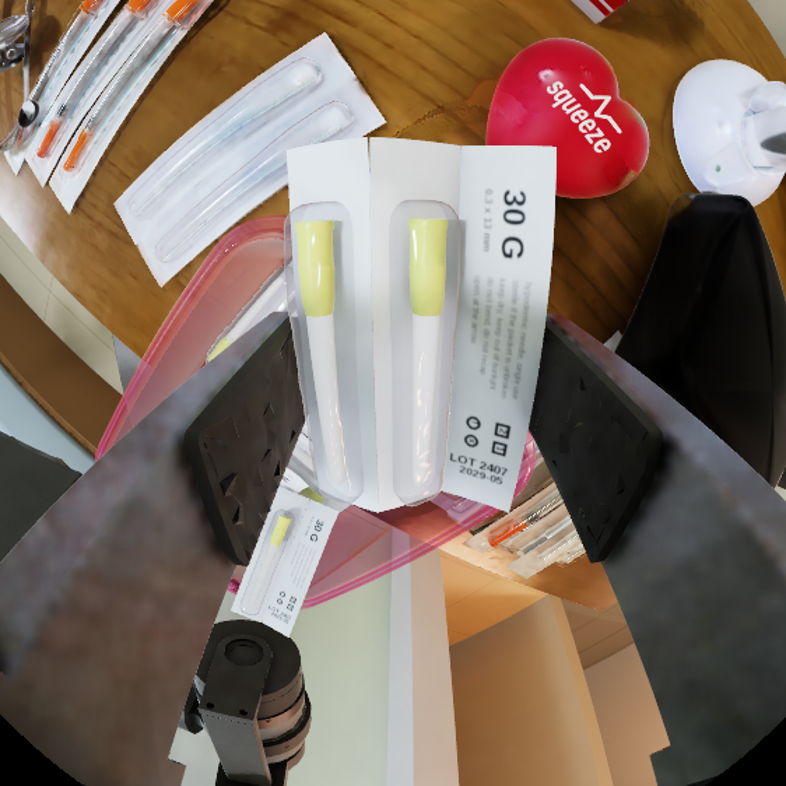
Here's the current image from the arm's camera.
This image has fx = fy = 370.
(1) State the distance between the gripper fingertips and the red heart.
A) 1.4 centimeters B) 2.7 centimeters C) 5.4 centimeters D) 10.6 centimeters
Solution: D)
(2) which way to nudge the arm for the syringe packet located at x=178, y=10, left or right
A) right B) left
Solution: B)
(3) What is the remaining forward travel for the fingers to reach the syringe packet located at x=178, y=10?
A) 8.3 centimeters B) 15.1 centimeters C) 4.5 centimeters D) 2.5 centimeters
Solution: A)
